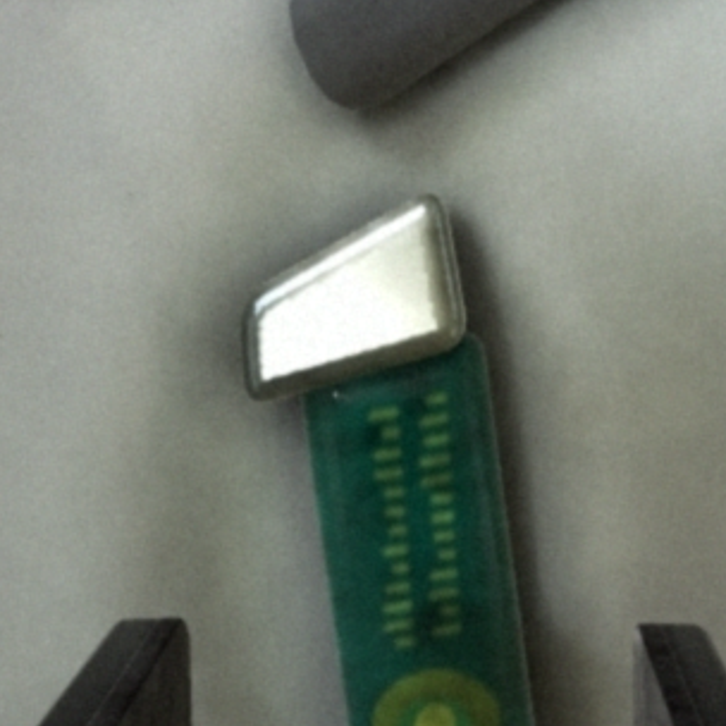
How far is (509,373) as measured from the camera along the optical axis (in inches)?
6.98

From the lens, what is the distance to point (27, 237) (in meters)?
0.180

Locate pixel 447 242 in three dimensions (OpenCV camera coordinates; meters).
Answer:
(0.011, -0.015, 0.164)

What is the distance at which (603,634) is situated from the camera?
18.2 cm

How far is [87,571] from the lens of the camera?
0.187 meters

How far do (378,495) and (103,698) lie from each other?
0.073 meters

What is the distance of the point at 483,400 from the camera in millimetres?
168

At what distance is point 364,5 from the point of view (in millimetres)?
164

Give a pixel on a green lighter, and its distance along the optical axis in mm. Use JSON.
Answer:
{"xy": [407, 533], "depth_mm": 169}

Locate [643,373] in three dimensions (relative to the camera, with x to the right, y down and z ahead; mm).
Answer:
(38, 1, 176)

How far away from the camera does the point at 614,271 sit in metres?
0.174

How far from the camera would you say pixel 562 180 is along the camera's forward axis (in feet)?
0.567

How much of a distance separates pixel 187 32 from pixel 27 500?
0.219 ft

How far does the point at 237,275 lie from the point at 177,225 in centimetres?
1.0
